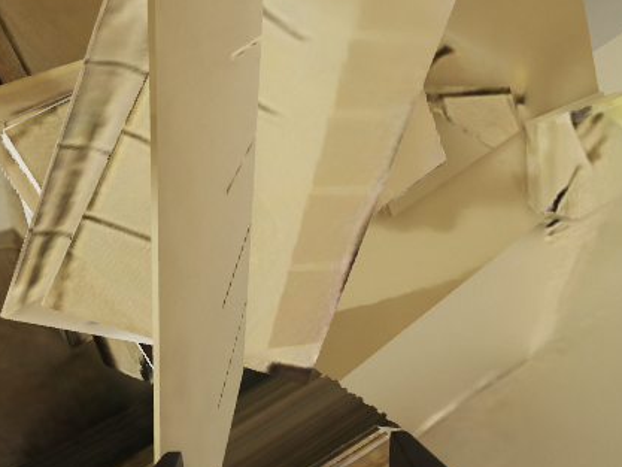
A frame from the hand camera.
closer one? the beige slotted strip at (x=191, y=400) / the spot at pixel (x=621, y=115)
The beige slotted strip at (x=191, y=400).
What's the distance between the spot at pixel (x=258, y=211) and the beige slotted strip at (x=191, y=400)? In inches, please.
8.2 inches.
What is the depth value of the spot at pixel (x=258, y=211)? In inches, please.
15.2 inches.
